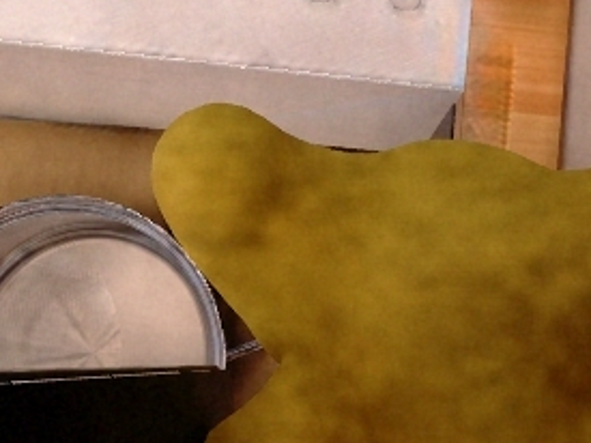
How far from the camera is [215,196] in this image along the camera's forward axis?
0.057 metres

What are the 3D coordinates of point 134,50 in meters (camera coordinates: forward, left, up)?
(0.151, 0.034, 0.036)

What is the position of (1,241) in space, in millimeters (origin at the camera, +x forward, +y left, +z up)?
(231, 92, -6)

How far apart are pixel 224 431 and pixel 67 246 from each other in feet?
0.628

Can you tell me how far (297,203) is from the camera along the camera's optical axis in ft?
0.199

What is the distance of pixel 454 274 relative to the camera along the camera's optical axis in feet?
0.195

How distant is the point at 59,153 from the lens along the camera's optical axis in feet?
0.820

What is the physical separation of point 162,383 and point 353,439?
0.070 feet

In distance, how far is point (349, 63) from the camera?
0.147 meters

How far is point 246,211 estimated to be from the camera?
0.058 m

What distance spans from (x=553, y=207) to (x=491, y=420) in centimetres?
1.9

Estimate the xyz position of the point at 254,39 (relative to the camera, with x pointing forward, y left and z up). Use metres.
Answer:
(0.149, 0.008, 0.038)

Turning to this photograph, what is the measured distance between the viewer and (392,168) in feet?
0.216

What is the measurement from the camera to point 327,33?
0.148 m

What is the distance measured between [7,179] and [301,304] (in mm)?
212

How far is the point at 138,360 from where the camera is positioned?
0.239 meters
